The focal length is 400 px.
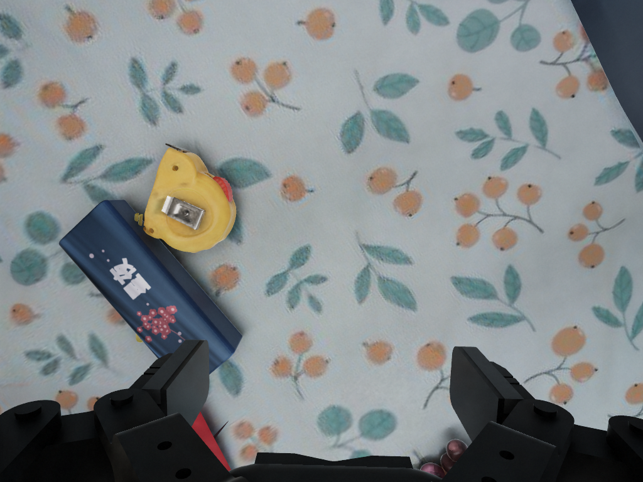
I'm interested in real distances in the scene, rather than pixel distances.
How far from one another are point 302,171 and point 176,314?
157 millimetres

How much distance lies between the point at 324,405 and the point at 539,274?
22.9 centimetres

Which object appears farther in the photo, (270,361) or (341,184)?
(270,361)

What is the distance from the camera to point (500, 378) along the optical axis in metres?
0.11

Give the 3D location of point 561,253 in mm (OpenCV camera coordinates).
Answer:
(211, 11, 354)

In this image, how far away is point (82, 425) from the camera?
0.310 ft

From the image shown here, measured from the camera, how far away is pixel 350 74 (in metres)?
0.33

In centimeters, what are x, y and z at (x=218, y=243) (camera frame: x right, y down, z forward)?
(-9.1, 0.3, 35.6)

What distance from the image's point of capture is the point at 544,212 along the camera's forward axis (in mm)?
349

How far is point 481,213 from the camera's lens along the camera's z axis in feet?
1.15

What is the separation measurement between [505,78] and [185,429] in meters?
0.35

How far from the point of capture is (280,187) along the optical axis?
34.9 cm

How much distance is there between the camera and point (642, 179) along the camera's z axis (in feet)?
1.12

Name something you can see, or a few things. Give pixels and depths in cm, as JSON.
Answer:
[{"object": "dark blue box", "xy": [160, 285], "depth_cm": 31.8}, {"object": "yellow tape measure", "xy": [178, 194], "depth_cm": 31.7}]

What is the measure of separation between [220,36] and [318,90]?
0.303ft

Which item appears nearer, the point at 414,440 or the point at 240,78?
the point at 240,78

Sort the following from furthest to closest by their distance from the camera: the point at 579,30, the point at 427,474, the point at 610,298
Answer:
the point at 610,298
the point at 579,30
the point at 427,474

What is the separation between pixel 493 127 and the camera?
13.35 inches
